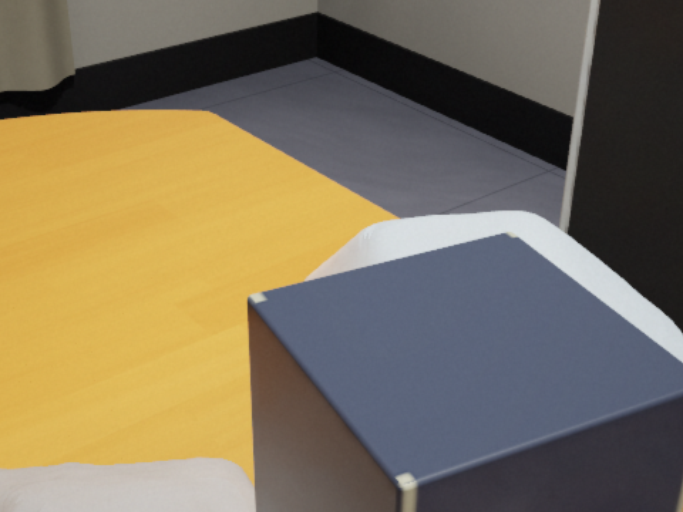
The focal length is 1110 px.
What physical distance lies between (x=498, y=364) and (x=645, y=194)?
32.55 inches

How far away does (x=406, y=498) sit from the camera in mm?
223

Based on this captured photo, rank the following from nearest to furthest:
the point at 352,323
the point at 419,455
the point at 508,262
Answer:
the point at 419,455, the point at 352,323, the point at 508,262

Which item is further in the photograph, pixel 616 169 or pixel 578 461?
pixel 616 169

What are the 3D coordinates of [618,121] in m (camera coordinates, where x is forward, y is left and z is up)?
(1.041, -0.259, 0.126)

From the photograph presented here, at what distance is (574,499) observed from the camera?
249 mm

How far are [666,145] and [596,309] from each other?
0.77m

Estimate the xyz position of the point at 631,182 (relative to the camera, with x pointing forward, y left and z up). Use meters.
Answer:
(1.051, -0.274, 0.069)

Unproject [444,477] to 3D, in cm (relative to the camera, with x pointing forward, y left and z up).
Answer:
(22.5, -2.1, -4.5)

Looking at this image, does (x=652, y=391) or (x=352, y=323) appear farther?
(x=352, y=323)

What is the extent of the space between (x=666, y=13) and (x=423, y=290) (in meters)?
0.76

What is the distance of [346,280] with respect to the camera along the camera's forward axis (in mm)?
290

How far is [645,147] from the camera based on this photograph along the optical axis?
102.5 cm

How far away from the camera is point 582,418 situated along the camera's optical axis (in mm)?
241

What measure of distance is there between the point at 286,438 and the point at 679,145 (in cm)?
79.6

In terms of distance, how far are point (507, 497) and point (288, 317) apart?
7.1cm

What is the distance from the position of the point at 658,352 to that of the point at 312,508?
92 mm

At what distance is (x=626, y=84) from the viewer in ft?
3.35

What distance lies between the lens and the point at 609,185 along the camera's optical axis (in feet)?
3.52

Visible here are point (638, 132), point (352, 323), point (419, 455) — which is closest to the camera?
point (419, 455)

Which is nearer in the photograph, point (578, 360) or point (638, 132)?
point (578, 360)

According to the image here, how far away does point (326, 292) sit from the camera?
0.936 ft

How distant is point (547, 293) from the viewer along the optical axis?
0.29m
